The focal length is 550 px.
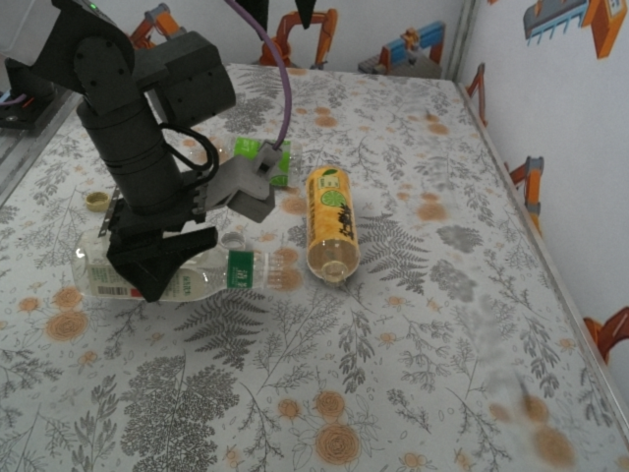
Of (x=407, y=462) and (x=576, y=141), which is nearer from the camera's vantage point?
(x=407, y=462)

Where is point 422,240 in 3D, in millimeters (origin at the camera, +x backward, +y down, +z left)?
(-739, 6, -146)

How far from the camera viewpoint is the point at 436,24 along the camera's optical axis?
3.820 ft

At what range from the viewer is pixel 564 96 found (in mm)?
740

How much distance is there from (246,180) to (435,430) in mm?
296

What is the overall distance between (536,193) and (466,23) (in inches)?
19.91

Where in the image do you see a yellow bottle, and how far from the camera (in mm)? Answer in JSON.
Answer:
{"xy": [329, 212], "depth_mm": 667}

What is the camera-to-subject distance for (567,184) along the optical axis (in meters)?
0.720

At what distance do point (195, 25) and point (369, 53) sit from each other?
0.378 m

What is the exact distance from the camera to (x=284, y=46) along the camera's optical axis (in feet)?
3.925

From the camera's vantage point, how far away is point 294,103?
1027 mm

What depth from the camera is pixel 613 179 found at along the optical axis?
617mm

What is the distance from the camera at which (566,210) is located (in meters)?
0.719

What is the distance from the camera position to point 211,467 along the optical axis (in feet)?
1.563

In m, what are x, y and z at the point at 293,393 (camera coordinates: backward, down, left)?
(-0.539, 0.155, 0.021)

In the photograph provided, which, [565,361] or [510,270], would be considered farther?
[510,270]

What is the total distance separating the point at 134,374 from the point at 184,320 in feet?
0.265

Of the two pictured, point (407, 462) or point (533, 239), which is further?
point (533, 239)
